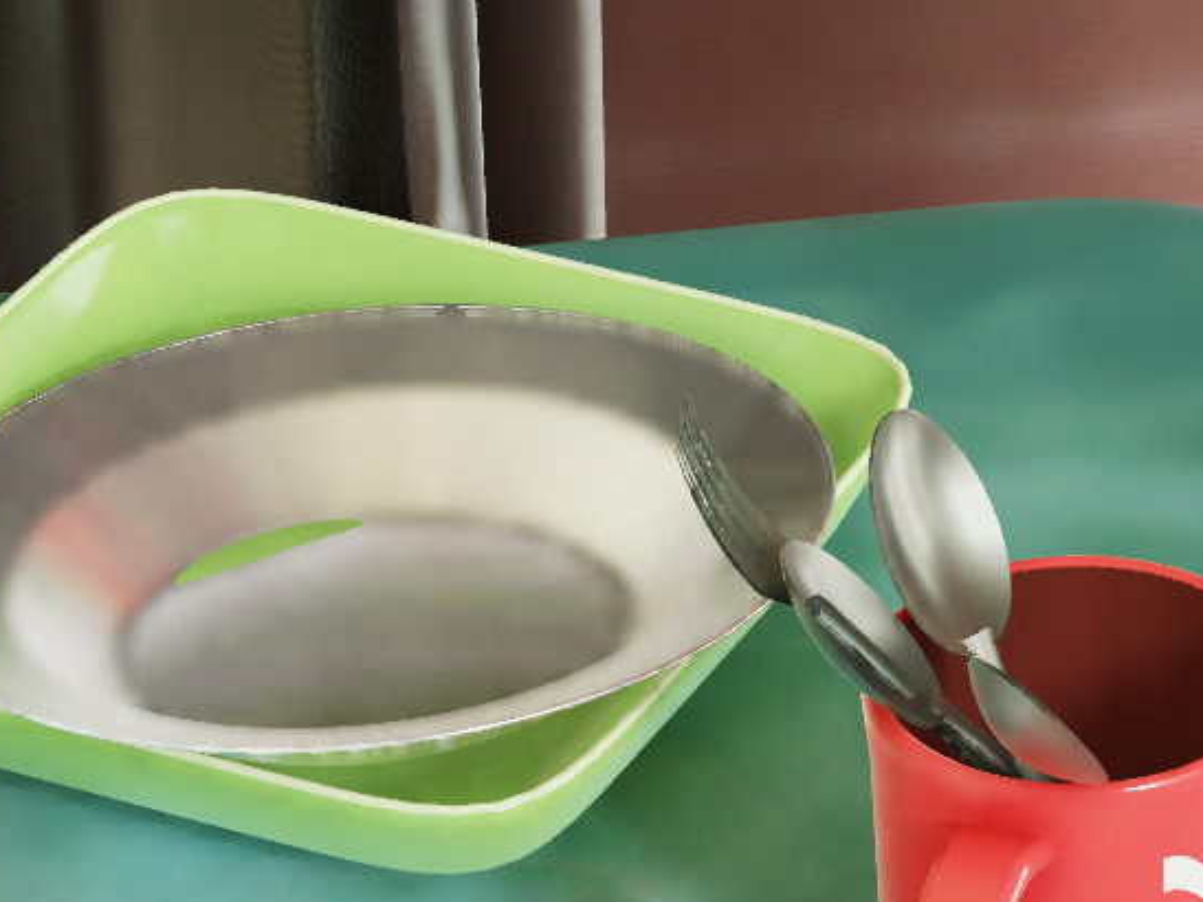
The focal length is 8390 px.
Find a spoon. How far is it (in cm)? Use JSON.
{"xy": [931, 480], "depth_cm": 169.5}
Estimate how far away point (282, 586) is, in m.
1.867
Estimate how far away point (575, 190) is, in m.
2.321
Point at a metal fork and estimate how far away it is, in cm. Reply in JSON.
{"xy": [762, 568], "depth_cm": 166.2}
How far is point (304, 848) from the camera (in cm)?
176.1
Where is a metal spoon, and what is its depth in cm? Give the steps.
Pixel: (1003, 709)
Opposite edges: (967, 669), (1081, 782)
Apparent size = sqrt((1081 - 967)^2 + (782 - 669)^2) = 161 px
Actual size: about 3.3 cm
Distance from the camera = focal length * actual size / apparent size = 8390 * 3.3 / 161 = 172.0 cm
